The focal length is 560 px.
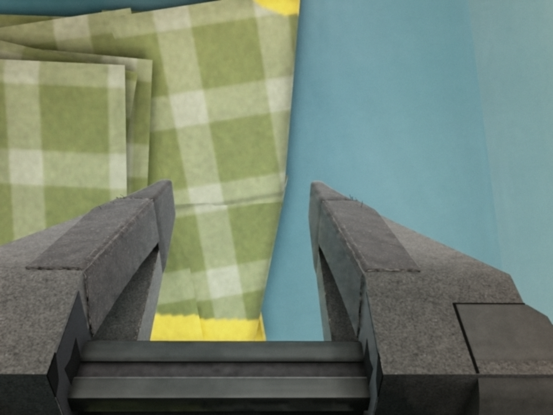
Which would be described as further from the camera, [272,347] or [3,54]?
[3,54]

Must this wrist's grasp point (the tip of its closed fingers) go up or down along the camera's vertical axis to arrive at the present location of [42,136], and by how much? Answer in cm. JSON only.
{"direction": "up", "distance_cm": 2.1}

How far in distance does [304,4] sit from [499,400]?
194 millimetres

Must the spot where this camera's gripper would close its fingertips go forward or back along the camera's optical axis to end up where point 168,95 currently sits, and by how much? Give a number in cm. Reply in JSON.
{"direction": "forward", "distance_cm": 6.4}

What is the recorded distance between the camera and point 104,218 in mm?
123

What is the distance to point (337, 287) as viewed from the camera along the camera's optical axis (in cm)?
14.5

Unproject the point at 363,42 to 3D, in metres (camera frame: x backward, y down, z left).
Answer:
(-0.242, -0.071, -0.038)

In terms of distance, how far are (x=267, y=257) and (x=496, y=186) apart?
0.370 ft

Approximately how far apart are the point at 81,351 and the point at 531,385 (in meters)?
0.070

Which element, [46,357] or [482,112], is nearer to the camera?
[46,357]

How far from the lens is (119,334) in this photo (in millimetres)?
133

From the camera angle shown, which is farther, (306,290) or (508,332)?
(306,290)

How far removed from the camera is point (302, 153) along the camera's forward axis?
0.256 meters

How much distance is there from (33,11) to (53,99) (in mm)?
50

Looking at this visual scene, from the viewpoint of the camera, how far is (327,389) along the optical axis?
0.089 metres

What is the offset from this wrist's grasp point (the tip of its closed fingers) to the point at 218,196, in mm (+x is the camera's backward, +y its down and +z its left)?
(-77, 2, 15)

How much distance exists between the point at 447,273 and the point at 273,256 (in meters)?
0.180

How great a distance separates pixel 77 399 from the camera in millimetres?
86

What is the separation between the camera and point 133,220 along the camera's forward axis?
0.408 ft

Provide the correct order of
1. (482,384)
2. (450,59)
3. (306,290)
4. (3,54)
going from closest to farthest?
(482,384)
(3,54)
(450,59)
(306,290)

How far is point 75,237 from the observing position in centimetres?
11.0

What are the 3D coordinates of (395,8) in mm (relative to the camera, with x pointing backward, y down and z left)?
(-238, -84, -50)

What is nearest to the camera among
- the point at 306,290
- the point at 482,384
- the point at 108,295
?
the point at 482,384

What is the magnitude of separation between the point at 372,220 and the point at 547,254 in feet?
0.616

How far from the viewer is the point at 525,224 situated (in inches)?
10.63

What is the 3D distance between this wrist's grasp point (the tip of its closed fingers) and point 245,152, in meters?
0.075

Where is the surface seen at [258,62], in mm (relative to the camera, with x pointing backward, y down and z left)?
(-233, -60, 8)
